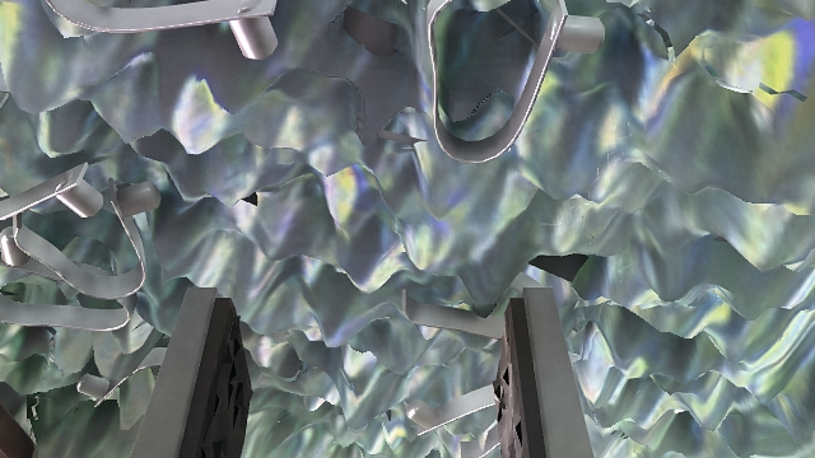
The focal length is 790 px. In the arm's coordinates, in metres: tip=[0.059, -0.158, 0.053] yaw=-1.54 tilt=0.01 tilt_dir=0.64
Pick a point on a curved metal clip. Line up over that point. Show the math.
Curved metal clip: at (592, 34)
Going straight down, the gripper lands at: (381, 132)
Error right in the picture ~ 0.036 m
Error up in the picture ~ 0.026 m
Picture right, in the arm's axes = (cos(yaw), sin(yaw)) = (cos(-1.54), sin(-1.54)) = (0.031, -1.000)
Picture up, in the arm's axes = (-sin(yaw), cos(yaw)) = (1.000, 0.031)
Move = error right * picture right + error up * picture up = 0.036 * (0.031, -1.000) + 0.026 * (1.000, 0.031) = (0.027, -0.035) m
Goal = tip + move = (0.059, -0.158) + (0.027, -0.035) = (0.086, -0.193) m
Distance to move = sqrt(0.027**2 + (-0.035)**2) = 0.044 m
Lined up to begin with (within 0.02 m)? 0.044 >= 0.02, so no
